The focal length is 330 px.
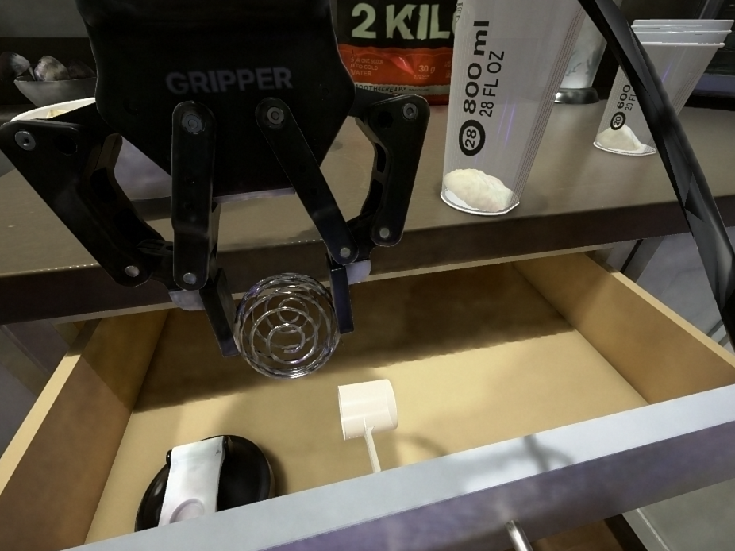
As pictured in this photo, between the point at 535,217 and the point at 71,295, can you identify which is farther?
the point at 535,217

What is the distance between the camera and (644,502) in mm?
270

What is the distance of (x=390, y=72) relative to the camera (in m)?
0.603

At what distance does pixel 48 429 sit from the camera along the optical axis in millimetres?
227

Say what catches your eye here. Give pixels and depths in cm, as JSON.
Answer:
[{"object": "white scoop", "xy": [378, 414], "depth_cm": 28.0}, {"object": "tall clear cup", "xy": [513, 72], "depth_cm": 21.6}]

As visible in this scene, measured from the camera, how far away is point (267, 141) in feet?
0.378

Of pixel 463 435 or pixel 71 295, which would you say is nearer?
pixel 71 295

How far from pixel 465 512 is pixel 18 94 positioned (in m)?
0.969

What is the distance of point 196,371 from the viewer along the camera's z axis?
36.3cm

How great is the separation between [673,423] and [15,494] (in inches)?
15.09

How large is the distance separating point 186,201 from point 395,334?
31.9cm

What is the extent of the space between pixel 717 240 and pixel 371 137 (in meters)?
0.113

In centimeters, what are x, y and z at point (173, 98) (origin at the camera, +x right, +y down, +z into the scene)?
(-6.2, -5.6, 10.9)

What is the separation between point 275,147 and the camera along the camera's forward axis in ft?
0.379

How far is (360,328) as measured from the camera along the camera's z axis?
413 millimetres

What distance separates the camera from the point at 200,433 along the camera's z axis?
0.307m

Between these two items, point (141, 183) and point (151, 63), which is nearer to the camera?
point (151, 63)

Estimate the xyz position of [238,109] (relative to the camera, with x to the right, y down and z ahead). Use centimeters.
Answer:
(-4.3, -5.6, 11.4)
